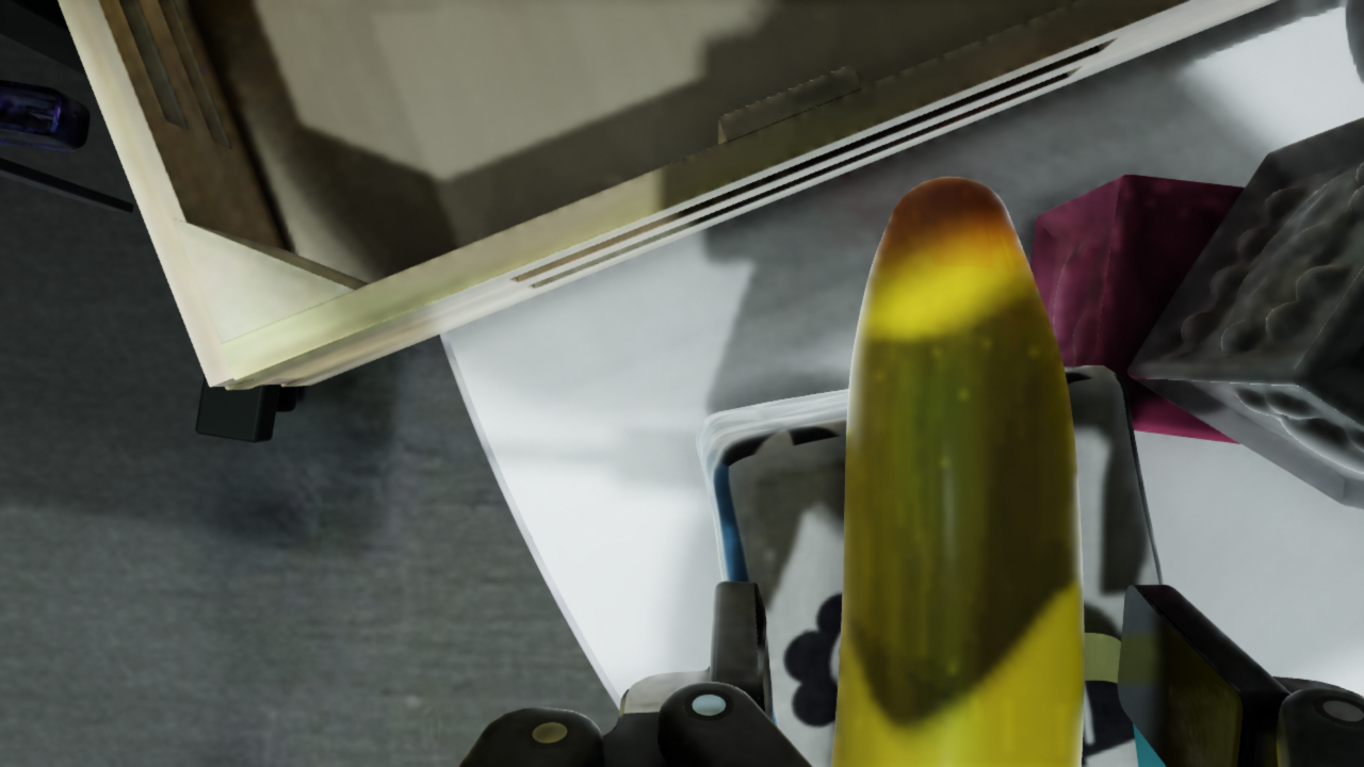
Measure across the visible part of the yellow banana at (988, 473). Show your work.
Real span ≈ 3.6 cm
Edge pixels: (845, 470), (1078, 476)
Span in the image = √((1078 - 845)² + (476 - 470)²) = 233 px
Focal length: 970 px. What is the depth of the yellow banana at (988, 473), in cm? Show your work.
Depth = focal length × real span / span in the image = 970 × 3.6 / 233 = 15.0 cm
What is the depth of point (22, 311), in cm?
101.5
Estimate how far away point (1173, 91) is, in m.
0.256
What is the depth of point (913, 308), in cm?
15.5
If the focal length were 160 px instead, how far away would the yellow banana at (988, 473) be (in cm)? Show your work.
Depth = focal length × real span / span in the image = 160 × 3.6 / 233 = 2.5 cm
